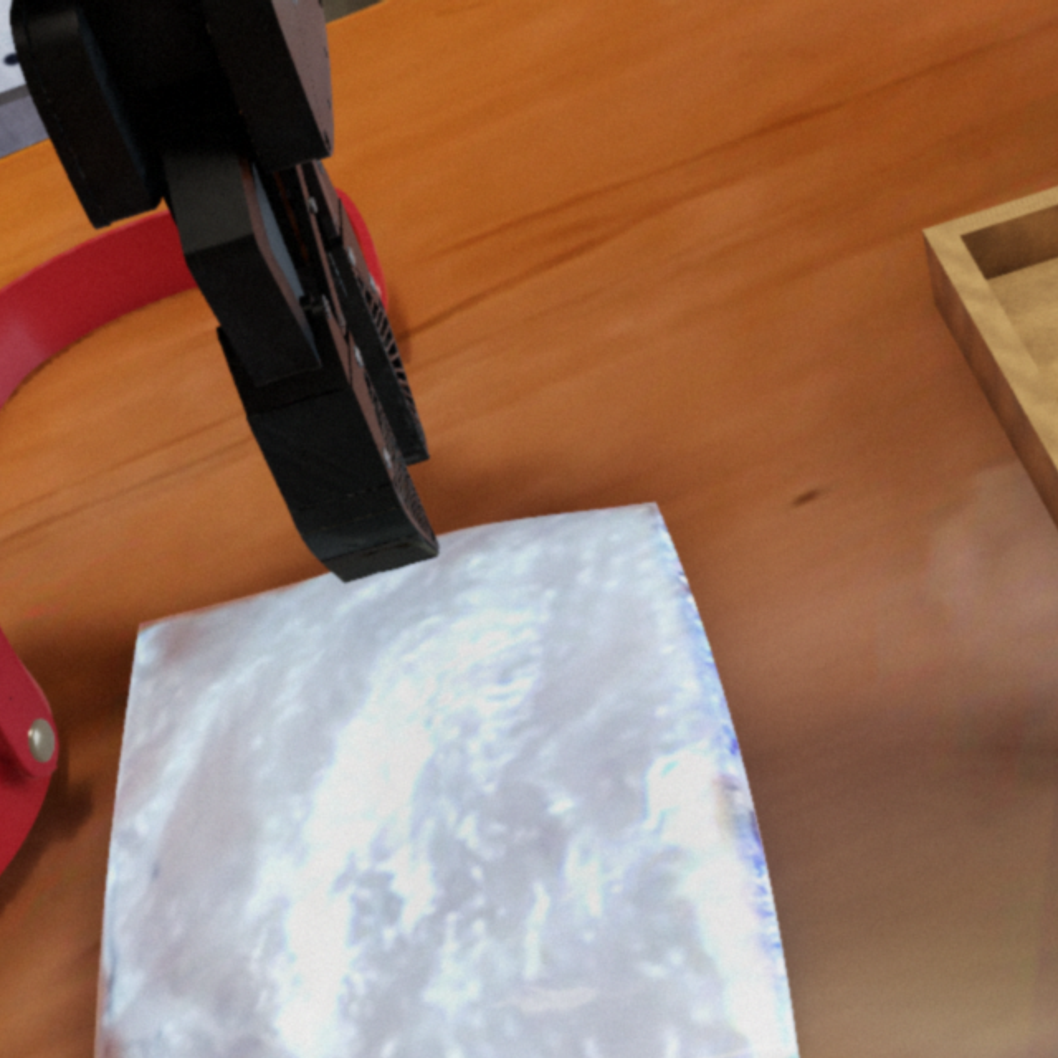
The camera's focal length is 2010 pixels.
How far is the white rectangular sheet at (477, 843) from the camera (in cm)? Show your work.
Physical size ≈ 15.6 cm
Endpoints: (100, 944), (745, 772)
Apparent size = √((745 - 100)² + (944 - 772)²) = 668 px
Depth = focal length · physical size / apparent size = 2010 · 15.6 / 668 = 46.9 cm
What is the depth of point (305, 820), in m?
0.478
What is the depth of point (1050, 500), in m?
0.488
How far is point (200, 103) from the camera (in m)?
0.438
